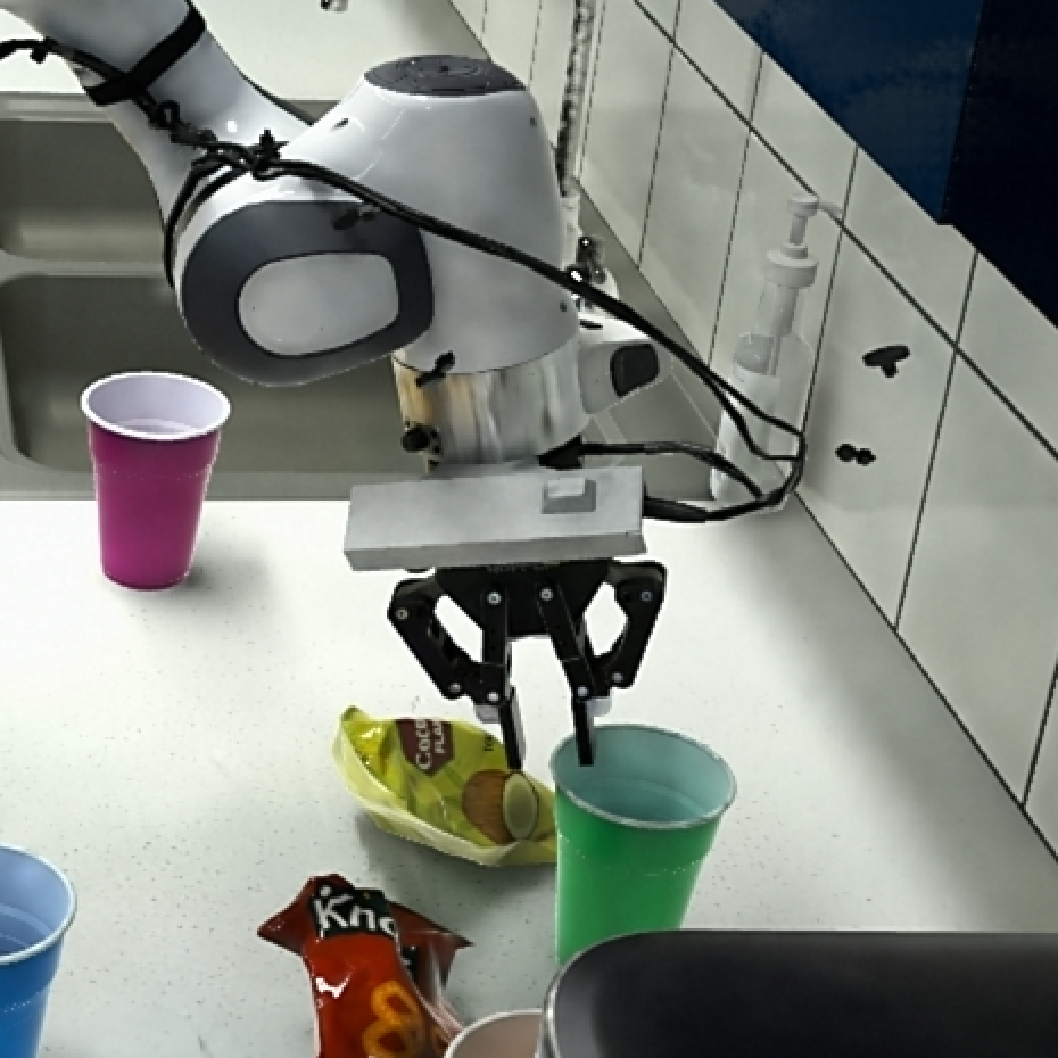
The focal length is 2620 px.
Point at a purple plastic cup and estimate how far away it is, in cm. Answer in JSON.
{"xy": [142, 422], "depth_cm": 167.7}
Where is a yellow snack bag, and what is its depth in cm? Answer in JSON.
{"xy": [453, 774], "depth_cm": 140.4}
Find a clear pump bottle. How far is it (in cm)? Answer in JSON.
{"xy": [790, 267], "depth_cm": 175.2}
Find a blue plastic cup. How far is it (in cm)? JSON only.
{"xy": [1, 943], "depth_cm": 120.8}
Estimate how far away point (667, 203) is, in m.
2.15
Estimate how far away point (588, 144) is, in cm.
237.1
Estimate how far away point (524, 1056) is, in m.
1.12
